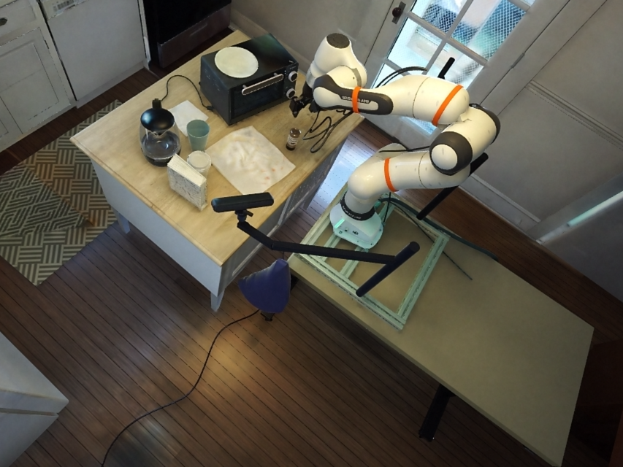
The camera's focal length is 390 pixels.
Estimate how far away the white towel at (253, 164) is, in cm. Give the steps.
True span ≈ 30.0 cm
Edges: (225, 136), (273, 184)
Span in the image = √((273 - 225)² + (184 - 136)²) = 68 px
Distance = focal length · true span / span in the image = 390 · 30.0 / 68 = 172.1 cm
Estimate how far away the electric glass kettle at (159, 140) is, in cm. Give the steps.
True span ≈ 24.4 cm
Edges: (159, 100), (159, 165)
Span in the image = 165 - 100 = 65 px
Distance = focal length · true span / span in the image = 390 · 24.4 / 65 = 146.4 cm
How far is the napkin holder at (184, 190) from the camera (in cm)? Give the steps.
True span ≈ 18.2 cm
Edges: (167, 170), (208, 199)
Span in the image = √((208 - 167)² + (199 - 170)²) = 50 px
Distance = focal length · true span / span in the image = 390 · 18.2 / 50 = 142.0 cm
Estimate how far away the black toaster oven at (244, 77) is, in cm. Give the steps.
True span ≈ 41.5 cm
Edges: (204, 95), (293, 57)
Span in the image = √((293 - 204)² + (95 - 57)²) = 97 px
Distance = focal length · true span / span in the image = 390 · 41.5 / 97 = 166.9 cm
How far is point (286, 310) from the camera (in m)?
2.320
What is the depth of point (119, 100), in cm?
278.3
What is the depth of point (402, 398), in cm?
221.2
